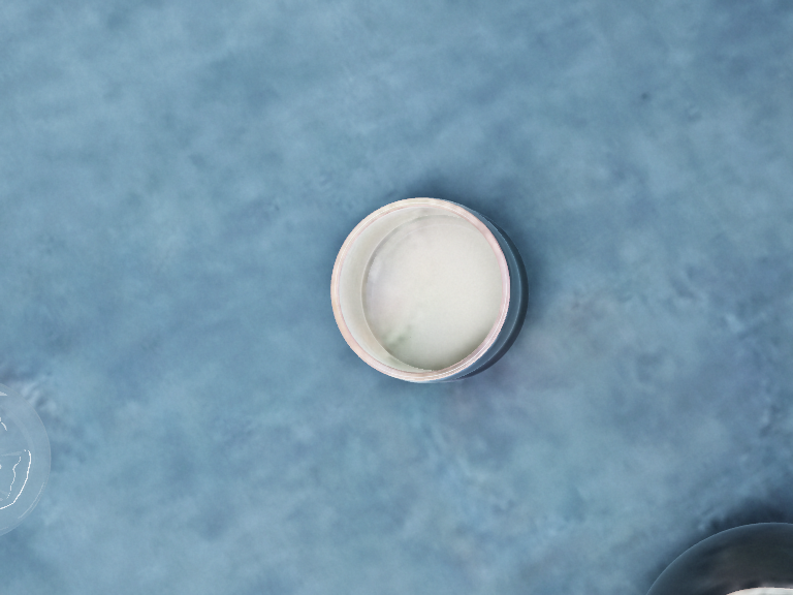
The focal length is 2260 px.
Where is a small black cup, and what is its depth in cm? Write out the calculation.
Pixel: (447, 270)
Endpoints: (335, 260), (524, 323)
Span in pixels = √((524 − 335)² + (323 − 260)²) = 199 px
Real span ≈ 6.5 cm
Depth = focal length × real span / span in pixels = 2260 × 6.5 / 199 = 73.8 cm
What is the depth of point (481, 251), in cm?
72.1
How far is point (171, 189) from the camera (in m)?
0.75
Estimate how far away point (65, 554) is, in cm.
75.1
